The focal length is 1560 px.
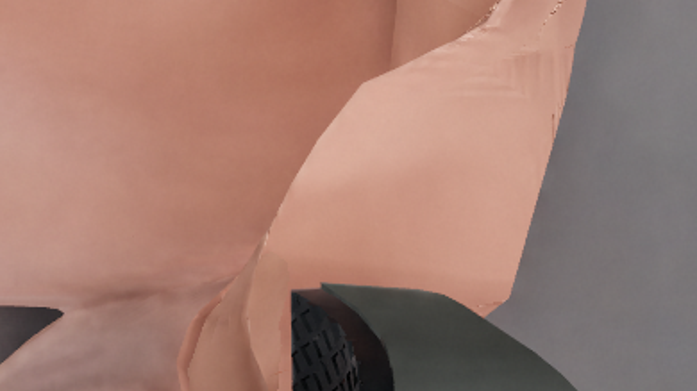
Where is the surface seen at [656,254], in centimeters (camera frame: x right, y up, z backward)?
(4.9, -0.9, -24.9)

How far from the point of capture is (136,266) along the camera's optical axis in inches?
8.95

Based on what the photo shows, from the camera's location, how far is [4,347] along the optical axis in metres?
0.237

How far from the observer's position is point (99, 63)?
0.708ft

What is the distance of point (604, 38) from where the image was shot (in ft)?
0.769

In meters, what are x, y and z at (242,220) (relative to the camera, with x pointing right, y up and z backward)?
(-0.015, -0.004, -0.227)

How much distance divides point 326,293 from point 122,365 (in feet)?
0.365

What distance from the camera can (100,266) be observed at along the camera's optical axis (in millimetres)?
226

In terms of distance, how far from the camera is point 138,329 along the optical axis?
23.1 cm

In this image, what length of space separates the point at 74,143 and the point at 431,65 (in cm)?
7.8

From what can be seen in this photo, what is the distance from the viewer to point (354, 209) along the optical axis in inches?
6.37

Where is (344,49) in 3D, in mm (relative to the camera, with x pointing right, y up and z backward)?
(-1, 21, -220)

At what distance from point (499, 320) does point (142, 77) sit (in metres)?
0.072

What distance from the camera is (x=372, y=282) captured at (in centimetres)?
17.1

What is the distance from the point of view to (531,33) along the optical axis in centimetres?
16.2
